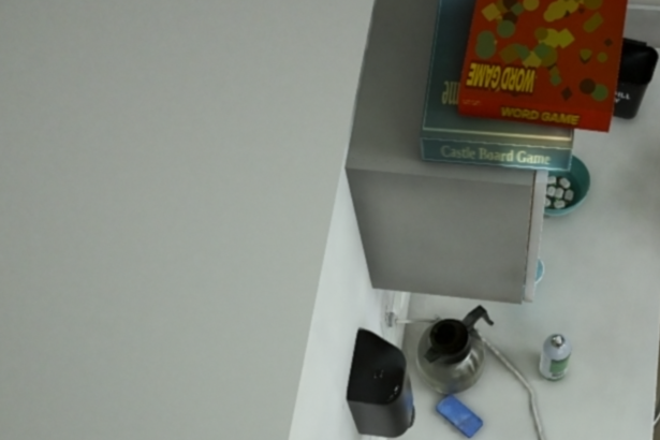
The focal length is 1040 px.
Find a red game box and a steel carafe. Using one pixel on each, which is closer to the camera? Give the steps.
Red game box: pixel (568, 72), depth: about 156.1 cm
Steel carafe: pixel (442, 366), depth: about 240.2 cm
Compare the depths: 156.1 < 240.2
Closer to the camera: red game box
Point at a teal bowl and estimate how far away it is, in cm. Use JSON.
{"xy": [581, 191], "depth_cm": 266.6}
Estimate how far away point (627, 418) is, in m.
2.461
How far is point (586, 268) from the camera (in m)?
2.604
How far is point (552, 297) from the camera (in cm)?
258.2
